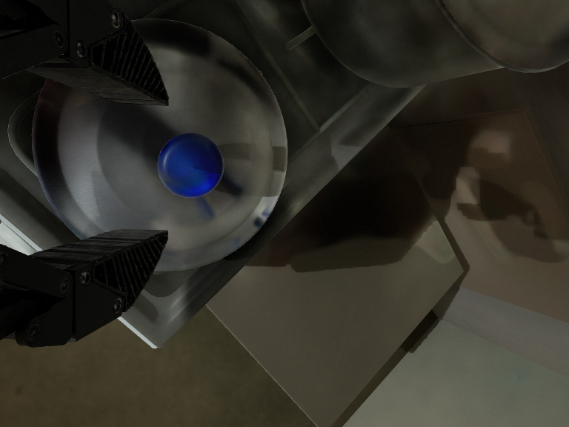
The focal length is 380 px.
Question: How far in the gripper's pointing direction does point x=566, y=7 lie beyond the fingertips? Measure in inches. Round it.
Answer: 4 in.

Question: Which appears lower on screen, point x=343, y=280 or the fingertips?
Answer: Point x=343, y=280.

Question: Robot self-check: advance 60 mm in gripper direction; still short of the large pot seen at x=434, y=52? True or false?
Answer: True.

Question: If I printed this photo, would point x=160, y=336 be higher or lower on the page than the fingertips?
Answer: Lower.

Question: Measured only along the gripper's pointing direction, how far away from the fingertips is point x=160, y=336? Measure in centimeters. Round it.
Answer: 10 cm.

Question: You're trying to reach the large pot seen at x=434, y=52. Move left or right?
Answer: Right.

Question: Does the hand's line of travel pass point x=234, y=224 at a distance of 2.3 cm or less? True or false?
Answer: False.

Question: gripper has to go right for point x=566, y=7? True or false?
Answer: True.

